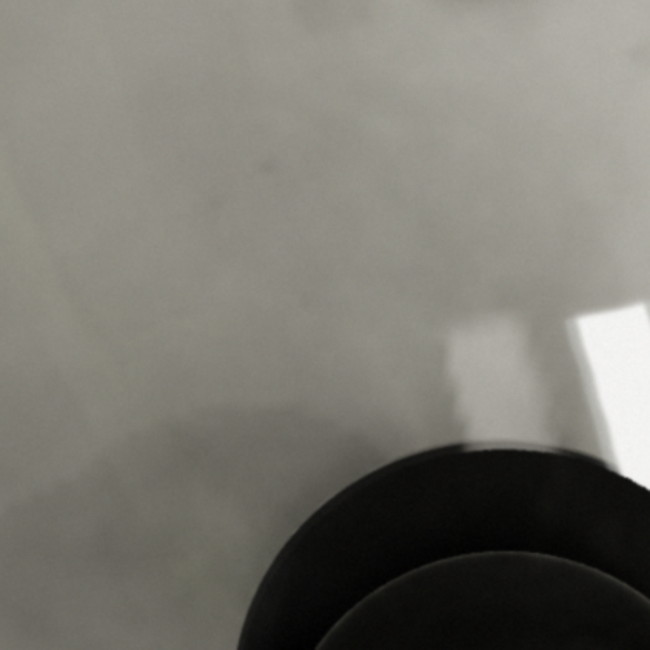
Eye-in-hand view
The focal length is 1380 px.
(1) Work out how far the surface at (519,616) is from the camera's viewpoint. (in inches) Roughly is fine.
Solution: Around 5 in
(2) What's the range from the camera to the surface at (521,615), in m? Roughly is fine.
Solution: Around 0.13 m
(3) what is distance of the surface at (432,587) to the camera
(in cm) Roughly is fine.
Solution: Around 13 cm
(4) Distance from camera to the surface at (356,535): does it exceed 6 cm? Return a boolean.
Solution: True
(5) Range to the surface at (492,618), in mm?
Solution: Around 128 mm
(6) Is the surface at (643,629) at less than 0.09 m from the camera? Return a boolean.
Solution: False
